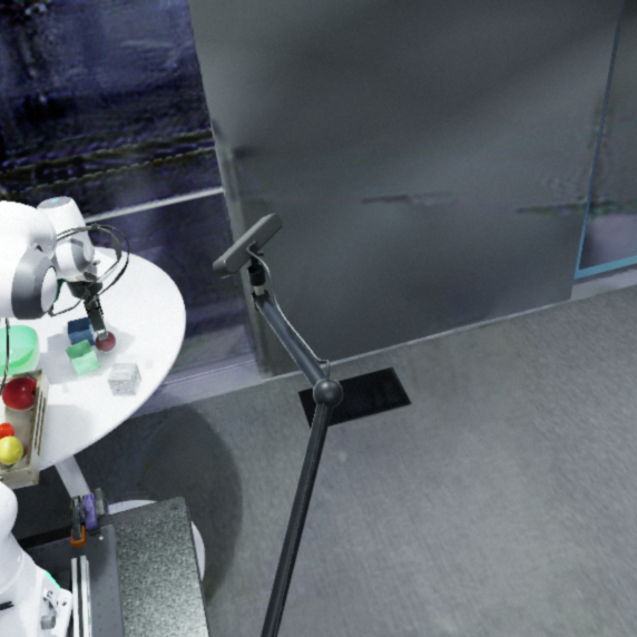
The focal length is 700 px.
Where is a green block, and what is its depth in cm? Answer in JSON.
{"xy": [89, 363], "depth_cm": 167.3}
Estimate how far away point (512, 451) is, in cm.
269.5
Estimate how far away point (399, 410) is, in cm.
292.3
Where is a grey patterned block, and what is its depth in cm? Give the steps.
Location: (121, 375)
Edge pixels: (124, 363), (124, 395)
Span in the image = 395 - 363 = 32 px
True span: about 7.3 cm
Depth = focal length * true span / span in the image = 700 * 7.3 / 32 = 159.7 cm
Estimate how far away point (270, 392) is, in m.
3.088
